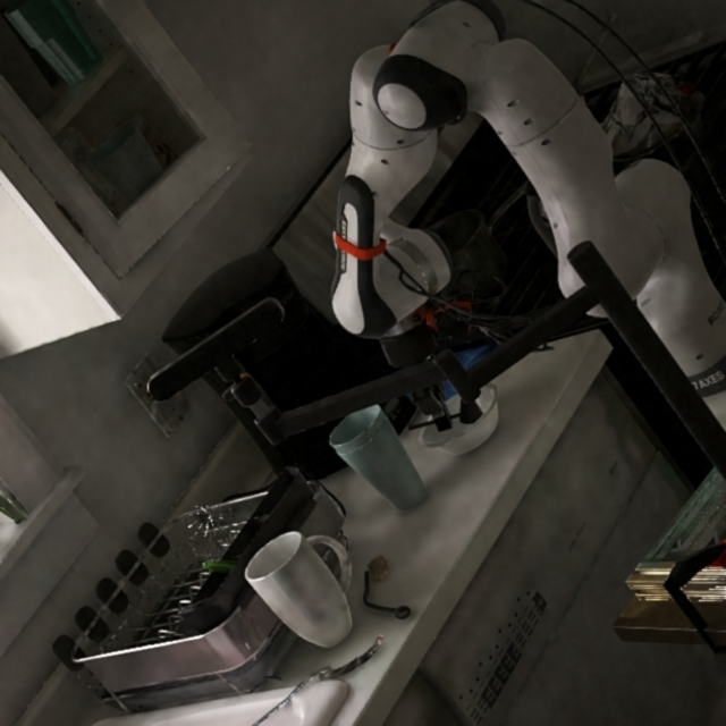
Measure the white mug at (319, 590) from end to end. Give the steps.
True size ≈ 15.7 cm
Edges: (269, 541), (351, 622)
Apparent size = sqrt((351 - 269)^2 + (622 - 541)^2) = 115 px
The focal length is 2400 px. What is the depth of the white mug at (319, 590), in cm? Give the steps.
Depth = focal length * true size / apparent size = 2400 * 15.7 / 115 = 327.7 cm
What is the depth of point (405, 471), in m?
3.438
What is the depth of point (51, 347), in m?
3.680
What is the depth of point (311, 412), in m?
2.657
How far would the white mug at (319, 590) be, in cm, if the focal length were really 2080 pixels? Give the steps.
Depth = focal length * true size / apparent size = 2080 * 15.7 / 115 = 284.0 cm
